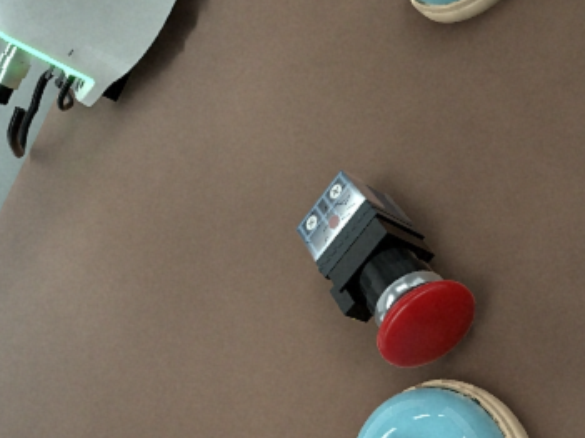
quick check: the spot at column 135, row 353 or the spot at column 45, row 363 closer to cam?
Options: the spot at column 45, row 363 | the spot at column 135, row 353
the spot at column 135, row 353

Guess how far the spot at column 197, row 290 is from the lens.
Options: 30.0 inches | 3.4 inches | 7.0 inches | 14.5 inches
14.5 inches

Give the depth of the spot at column 35, row 200 relative to the camera.
Options: 17.2 inches | 24.1 inches
24.1 inches

Is the spot at column 44, row 140 less than 50 inches from the camera?
Options: Yes | No
Yes

Is the spot at column 65, row 297 less than 32 inches from the camera?
Options: Yes | No
Yes

How far back from the lens is the spot at column 297, row 207?
Options: 6.0 inches | 12.8 inches
12.8 inches

